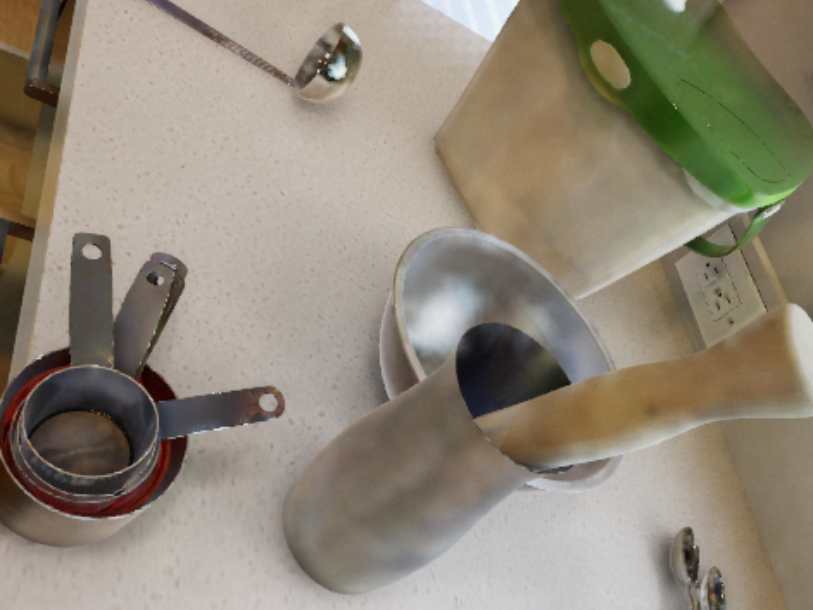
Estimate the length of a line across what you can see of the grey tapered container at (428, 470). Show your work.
Real span: about 17.3 cm
Edges: (303, 570), (560, 366)
Span in the image = sqrt((560 - 303)^2 + (570 - 366)^2) = 328 px
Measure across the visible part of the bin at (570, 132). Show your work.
Real span: about 26.5 cm
Edges: (495, 39), (762, 229)
Span in the image = sqrt((762 - 495)^2 + (229 - 39)^2) = 328 px
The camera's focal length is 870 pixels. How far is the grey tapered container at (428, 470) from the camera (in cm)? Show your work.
Depth = focal length * real span / span in the image = 870 * 17.3 / 328 = 45.9 cm
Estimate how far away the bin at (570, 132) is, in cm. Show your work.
Depth = focal length * real span / span in the image = 870 * 26.5 / 328 = 70.3 cm
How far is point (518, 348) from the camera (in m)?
0.437
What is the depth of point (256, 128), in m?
0.646
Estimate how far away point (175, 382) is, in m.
0.479
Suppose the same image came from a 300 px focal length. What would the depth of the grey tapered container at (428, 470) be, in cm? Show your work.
Depth = focal length * real span / span in the image = 300 * 17.3 / 328 = 15.8 cm
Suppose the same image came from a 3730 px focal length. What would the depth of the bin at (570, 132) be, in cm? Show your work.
Depth = focal length * real span / span in the image = 3730 * 26.5 / 328 = 301.4 cm
